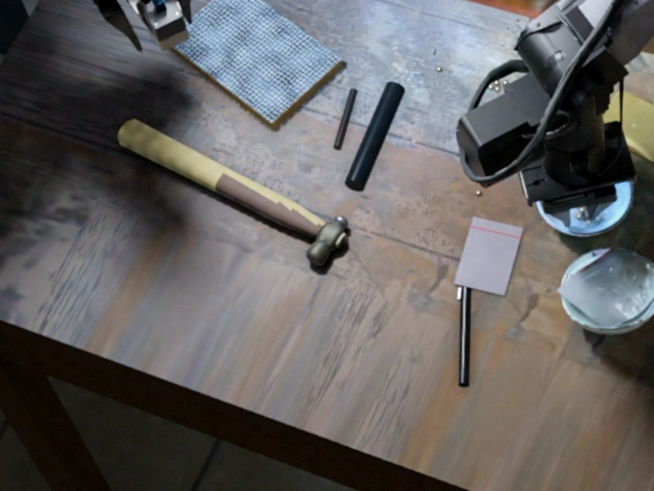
I'm wondering whether the flat rectangular bag seen at (x=485, y=261) is less wide than 0.3ft.
[A] Yes
[B] No
[A] Yes

How far off is the wooden handled hammer from whoever took this picture?
[A] 6.8ft
[B] 13.8ft
[C] 3.4ft
[A] 6.8ft

